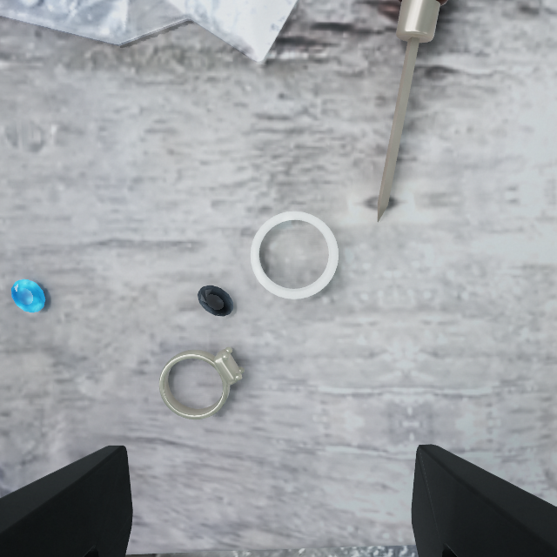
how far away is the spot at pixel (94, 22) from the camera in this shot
4.7 inches.

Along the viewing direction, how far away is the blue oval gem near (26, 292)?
Close to 5.0 inches.

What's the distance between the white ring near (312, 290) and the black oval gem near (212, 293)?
Somewhere around 1.0 inches.

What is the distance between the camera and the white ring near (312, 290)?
Approximately 4.9 inches.

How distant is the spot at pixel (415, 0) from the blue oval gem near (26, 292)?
Around 4.4 inches.

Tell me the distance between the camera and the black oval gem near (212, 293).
Looks like 5.0 inches.

